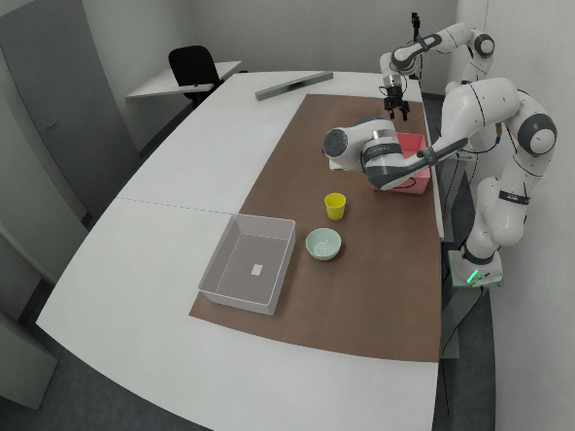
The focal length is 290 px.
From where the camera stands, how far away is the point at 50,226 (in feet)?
4.879

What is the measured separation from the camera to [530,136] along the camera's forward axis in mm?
459

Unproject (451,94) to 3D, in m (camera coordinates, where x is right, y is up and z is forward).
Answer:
(0.360, 0.270, 0.543)

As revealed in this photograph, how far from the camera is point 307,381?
2.383ft

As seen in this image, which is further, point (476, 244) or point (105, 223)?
point (105, 223)

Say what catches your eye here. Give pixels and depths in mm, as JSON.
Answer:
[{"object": "clear box", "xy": [253, 263], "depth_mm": 1017}, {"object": "yellow cup", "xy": [335, 214], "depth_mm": 1068}, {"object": "light green bowl", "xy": [319, 248], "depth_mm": 1016}]

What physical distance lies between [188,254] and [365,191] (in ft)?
2.471

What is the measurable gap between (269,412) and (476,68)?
161.8 cm

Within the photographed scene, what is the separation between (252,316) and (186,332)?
0.753 feet

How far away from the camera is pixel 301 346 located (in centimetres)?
80.0

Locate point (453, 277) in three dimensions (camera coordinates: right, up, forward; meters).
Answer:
(0.621, -0.243, 0.975)

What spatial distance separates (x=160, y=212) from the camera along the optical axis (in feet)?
4.188

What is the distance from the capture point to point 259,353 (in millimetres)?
800

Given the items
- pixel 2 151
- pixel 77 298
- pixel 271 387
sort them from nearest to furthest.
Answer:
pixel 271 387, pixel 77 298, pixel 2 151

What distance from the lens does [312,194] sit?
1213 millimetres

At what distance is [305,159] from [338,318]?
0.795 meters

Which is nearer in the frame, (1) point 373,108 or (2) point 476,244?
(2) point 476,244

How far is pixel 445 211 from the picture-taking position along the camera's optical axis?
1.761 meters
